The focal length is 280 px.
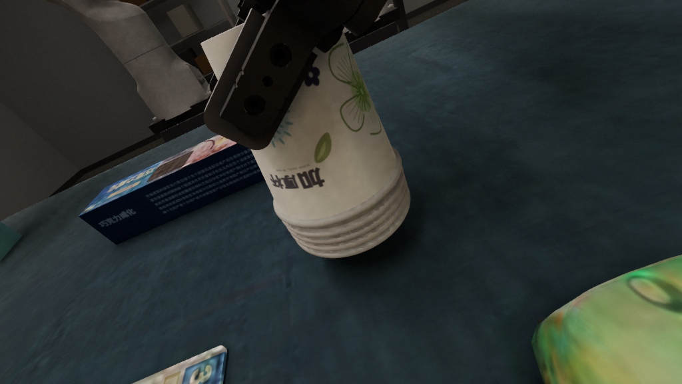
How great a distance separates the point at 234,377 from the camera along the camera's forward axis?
0.483 feet

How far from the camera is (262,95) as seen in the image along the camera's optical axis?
3.28 inches

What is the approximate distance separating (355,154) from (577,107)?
193mm

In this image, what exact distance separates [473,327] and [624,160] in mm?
131

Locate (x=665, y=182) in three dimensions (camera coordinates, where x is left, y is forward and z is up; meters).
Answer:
(-0.160, 0.139, 0.005)

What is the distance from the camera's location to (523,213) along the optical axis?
15.6 cm

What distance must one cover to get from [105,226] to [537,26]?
53.9cm

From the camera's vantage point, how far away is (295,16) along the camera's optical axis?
2.90 inches

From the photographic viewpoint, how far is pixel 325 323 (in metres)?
0.15

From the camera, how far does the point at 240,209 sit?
274 mm

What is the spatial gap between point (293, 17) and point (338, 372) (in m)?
0.14

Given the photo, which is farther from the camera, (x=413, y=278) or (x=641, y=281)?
(x=413, y=278)

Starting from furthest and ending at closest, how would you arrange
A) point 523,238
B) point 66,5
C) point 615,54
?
point 66,5 > point 615,54 > point 523,238

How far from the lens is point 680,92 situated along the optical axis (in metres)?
0.18

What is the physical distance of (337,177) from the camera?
0.12m

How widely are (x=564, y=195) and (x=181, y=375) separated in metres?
0.23

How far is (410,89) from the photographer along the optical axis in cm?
33.6

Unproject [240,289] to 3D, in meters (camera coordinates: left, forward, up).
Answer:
(0.069, 0.193, -0.067)

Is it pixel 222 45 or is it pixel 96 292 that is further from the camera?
pixel 96 292

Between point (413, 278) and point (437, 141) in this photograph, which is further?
point (437, 141)

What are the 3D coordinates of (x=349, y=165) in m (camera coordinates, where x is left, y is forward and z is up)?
(-0.004, 0.117, 0.011)

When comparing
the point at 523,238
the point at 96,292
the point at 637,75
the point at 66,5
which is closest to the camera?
the point at 523,238
